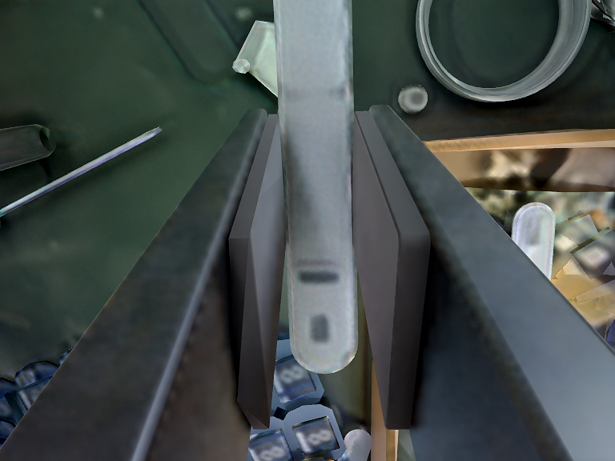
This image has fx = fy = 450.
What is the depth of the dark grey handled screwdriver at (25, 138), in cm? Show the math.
Real size ~ 1.3 cm
Opposite edges: (23, 125), (29, 162)
Apparent size = sqrt((29 - 23)**2 + (162 - 125)**2) = 37 px
Distance = focal length * real size / apparent size = 450 * 1.3 / 37 = 15.8 cm
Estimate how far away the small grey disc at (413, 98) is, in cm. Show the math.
Real size ~ 1.1 cm
Opposite edges: (413, 83), (413, 113)
Apparent size = 113 - 83 = 30 px
Distance = focal length * real size / apparent size = 450 * 1.1 / 30 = 16.5 cm
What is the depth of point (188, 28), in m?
0.168
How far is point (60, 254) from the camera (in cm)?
18.6
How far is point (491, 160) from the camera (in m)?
0.172
